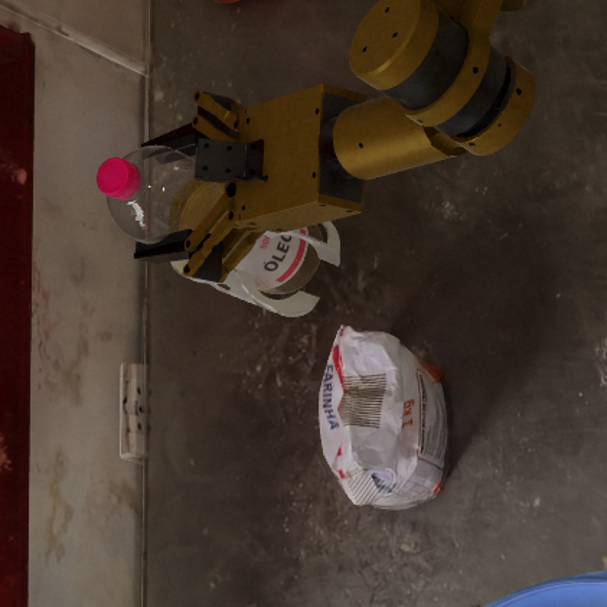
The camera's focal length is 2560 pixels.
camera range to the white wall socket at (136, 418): 2.1 m
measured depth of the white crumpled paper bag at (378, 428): 1.9 m
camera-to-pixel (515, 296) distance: 2.0 m
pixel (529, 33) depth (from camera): 2.0 m
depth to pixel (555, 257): 2.0 m
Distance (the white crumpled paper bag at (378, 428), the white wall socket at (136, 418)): 0.3 m
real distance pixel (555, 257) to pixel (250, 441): 0.3 m
